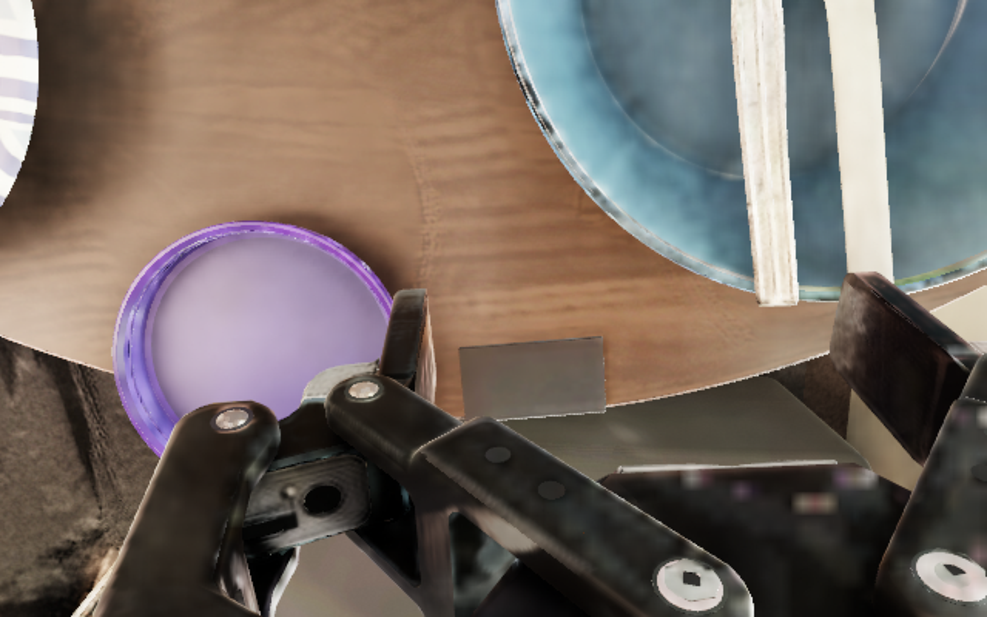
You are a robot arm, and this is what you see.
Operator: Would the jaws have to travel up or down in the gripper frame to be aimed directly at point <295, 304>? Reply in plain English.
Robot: To aim directly at point <295, 304>, the end effector must shift, in its own frame, down.
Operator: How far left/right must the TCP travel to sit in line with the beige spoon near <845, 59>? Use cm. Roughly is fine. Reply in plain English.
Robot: Seen from the wrist camera, the beige spoon near <845, 59> is offset from the fingertips by 6 centimeters to the right.
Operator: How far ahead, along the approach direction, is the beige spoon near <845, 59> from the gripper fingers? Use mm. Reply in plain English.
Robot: Counting only the direction the gripper points, the beige spoon near <845, 59> is ahead of the jaw tips by 48 millimeters.
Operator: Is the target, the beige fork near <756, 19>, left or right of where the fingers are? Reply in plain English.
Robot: The side of the gripper that the beige fork near <756, 19> is on is the right.
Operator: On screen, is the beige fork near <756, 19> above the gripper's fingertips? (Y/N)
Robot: Y.
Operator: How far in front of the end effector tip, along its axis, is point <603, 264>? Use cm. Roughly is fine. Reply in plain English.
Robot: Point <603, 264> lies ahead of the gripper tips, along the gripper axis, by 8 centimeters.
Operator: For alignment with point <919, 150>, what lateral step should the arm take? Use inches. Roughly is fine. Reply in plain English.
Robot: The left-right offset of point <919, 150> with respect to the end effector is 4 inches to the right.
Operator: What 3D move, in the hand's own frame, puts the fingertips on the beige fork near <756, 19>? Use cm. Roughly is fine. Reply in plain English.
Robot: The fingertips will meet the beige fork near <756, 19> after a gripper-frame move of 4 centimeters to the right, 5 centimeters up and 5 centimeters forward.
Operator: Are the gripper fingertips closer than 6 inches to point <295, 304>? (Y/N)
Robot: Y
